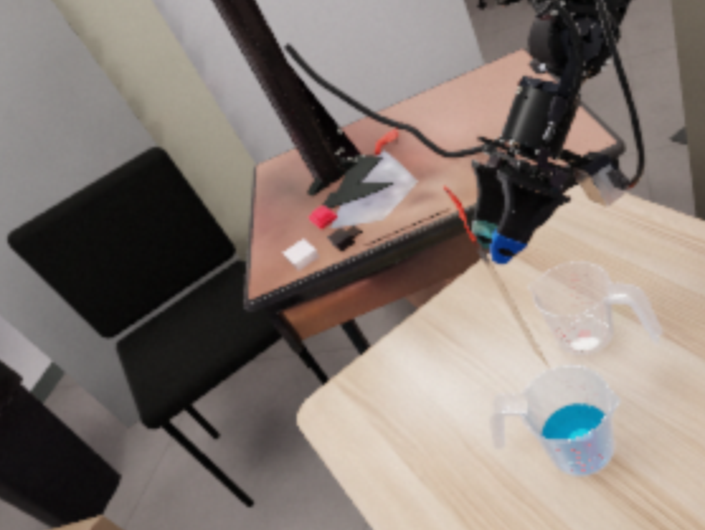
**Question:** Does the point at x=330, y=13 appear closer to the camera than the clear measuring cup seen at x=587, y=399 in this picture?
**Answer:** No.

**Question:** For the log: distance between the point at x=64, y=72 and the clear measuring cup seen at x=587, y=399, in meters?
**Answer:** 1.69m.

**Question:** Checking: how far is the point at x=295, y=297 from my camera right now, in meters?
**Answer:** 1.15m.

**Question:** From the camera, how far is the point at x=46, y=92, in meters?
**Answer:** 1.84m.

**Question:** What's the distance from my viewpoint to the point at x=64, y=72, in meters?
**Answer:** 1.84m.

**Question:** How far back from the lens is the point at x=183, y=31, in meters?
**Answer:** 2.01m.

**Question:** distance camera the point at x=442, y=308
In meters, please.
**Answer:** 0.93m.

